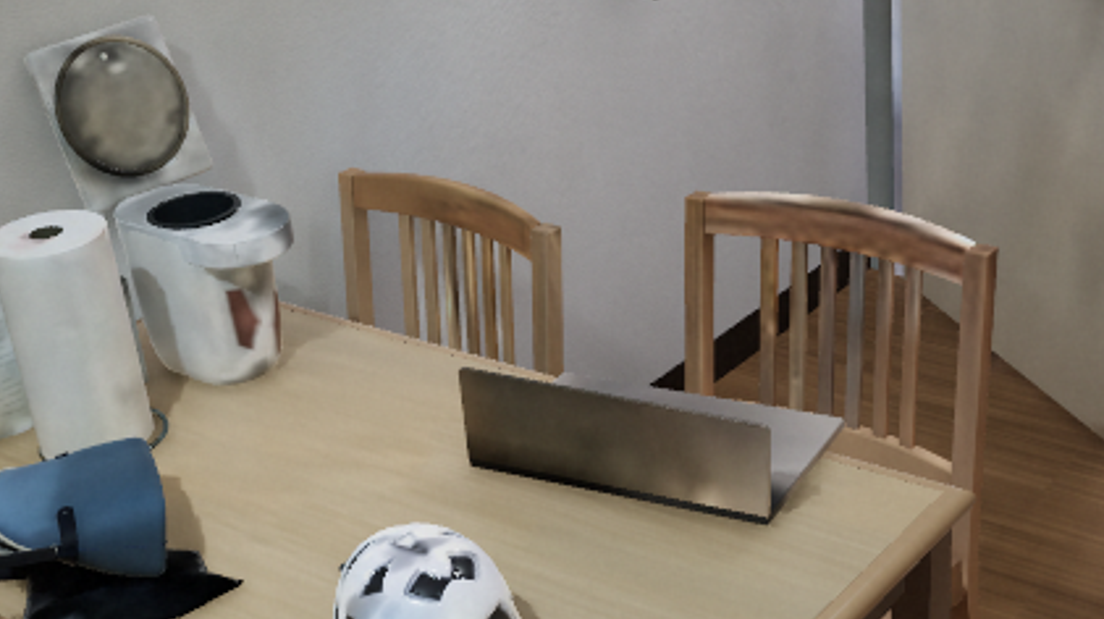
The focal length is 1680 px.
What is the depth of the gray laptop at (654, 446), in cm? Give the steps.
Physical size ~ 40.0 cm
Edges: (464, 415), (807, 472)
Size in pixels = sqrt((807 - 464)**2 + (472 - 415)**2) = 348 px
Distance = focal length * physical size / size in pixels = 1680 * 40.0 / 348 = 193.1 cm
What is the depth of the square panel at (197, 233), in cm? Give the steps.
Physical size ~ 51.1 cm
Edges: (99, 29), (265, 372)
Size in pixels = sqrt((265 - 99)**2 + (372 - 29)**2) = 381 px
Distance = focal length * physical size / size in pixels = 1680 * 51.1 / 381 = 225.3 cm
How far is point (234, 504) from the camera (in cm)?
196.7
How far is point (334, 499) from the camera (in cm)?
195.5
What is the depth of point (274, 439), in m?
2.102
